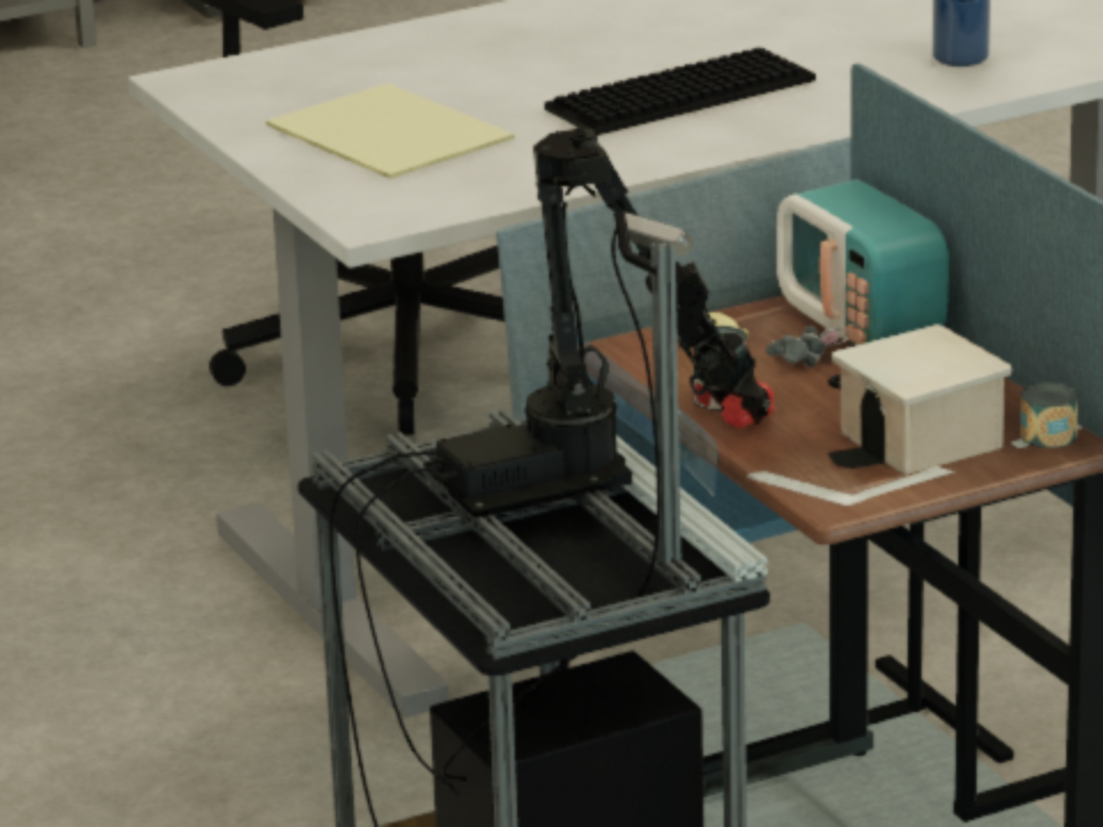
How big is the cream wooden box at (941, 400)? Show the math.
Real span ≈ 18.4 cm
Opposite edges: (841, 396), (1003, 403)
Span in the image = √((1003 − 841)² + (403 − 396)²) = 162 px
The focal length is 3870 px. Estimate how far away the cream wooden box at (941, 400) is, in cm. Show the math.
Distance = focal length × real span / span in the image = 3870 × 18.4 / 162 = 439.6 cm
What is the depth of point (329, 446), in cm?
537.6
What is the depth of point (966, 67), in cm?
535.4
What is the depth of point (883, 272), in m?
4.57
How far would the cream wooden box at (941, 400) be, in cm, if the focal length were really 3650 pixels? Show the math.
Distance = focal length × real span / span in the image = 3650 × 18.4 / 162 = 414.6 cm
